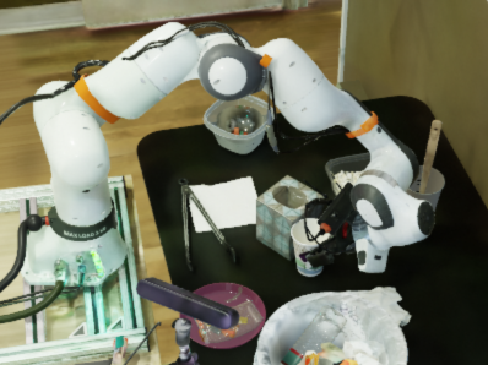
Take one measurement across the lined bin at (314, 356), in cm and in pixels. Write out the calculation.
True size ≈ 27.3 cm
Endpoints: (256, 351), (406, 364)
Size in the image = √((406 - 256)² + (364 - 351)²) = 151 px
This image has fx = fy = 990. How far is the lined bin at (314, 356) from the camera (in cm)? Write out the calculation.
Distance from the camera = focal length × true size / size in the image = 990 × 27.3 / 151 = 179.0 cm
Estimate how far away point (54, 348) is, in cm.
200.5
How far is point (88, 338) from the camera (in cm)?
201.5
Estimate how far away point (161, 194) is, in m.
2.439
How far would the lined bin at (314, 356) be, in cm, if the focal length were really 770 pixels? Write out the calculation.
Distance from the camera = focal length × true size / size in the image = 770 × 27.3 / 151 = 139.2 cm
